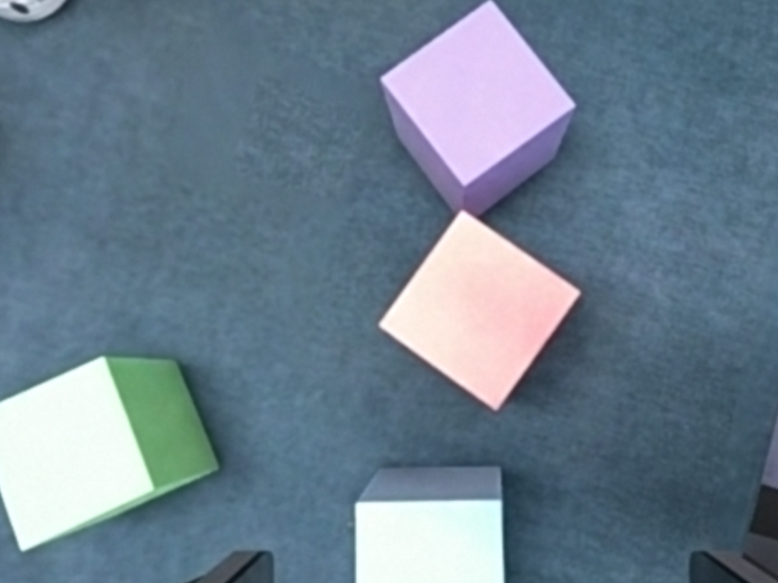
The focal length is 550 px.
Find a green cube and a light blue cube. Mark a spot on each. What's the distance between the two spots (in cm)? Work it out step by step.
Green cube: pixel (42, 451), depth ~ 26.7 cm
Light blue cube: pixel (412, 565), depth ~ 25.9 cm
Difference in the image plane ~ 18.6 cm
Depth difference = 26.7 - 25.9 = 0.8 cm
Total distance = sqrt(difference in the image plane**2 + depth difference**2) = sqrt(18.6**2 + 0.8**2) = 18.6 cm
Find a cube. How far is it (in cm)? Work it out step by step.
Position in the image: (484, 284)
Opposite edges: (436, 368), (521, 250)
Apparent span = sqrt((521 - 436)**2 + (368 - 250)**2) = 145 px
Actual span ~ 7.0 cm
Depth = focal length * actual span / apparent span = 550 * 7.0 / 145 = 26.6 cm
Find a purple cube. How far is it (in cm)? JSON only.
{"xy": [511, 111], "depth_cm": 27.4}
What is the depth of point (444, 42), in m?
0.277
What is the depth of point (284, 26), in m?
0.351
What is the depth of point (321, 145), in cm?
34.6
